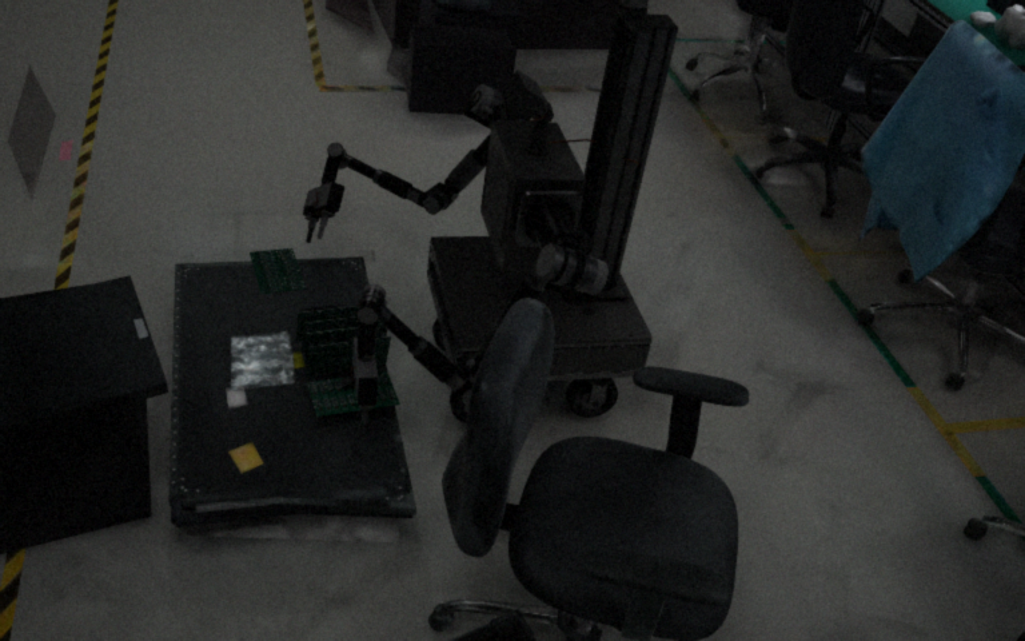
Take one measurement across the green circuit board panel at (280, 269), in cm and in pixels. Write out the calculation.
Physical size ~ 13.3 cm
Endpoints: (255, 273), (298, 268)
Size in the image = sqrt((298 - 255)**2 + (273 - 268)**2) = 43 px
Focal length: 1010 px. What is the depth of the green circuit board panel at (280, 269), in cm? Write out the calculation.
Distance from the camera = focal length * physical size / size in the image = 1010 * 13.3 / 43 = 312.4 cm
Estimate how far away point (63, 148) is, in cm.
382.6
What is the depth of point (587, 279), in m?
2.339
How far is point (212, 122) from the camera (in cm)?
413.0
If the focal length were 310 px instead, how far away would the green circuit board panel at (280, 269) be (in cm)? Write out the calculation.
Distance from the camera = focal length * physical size / size in the image = 310 * 13.3 / 43 = 95.9 cm
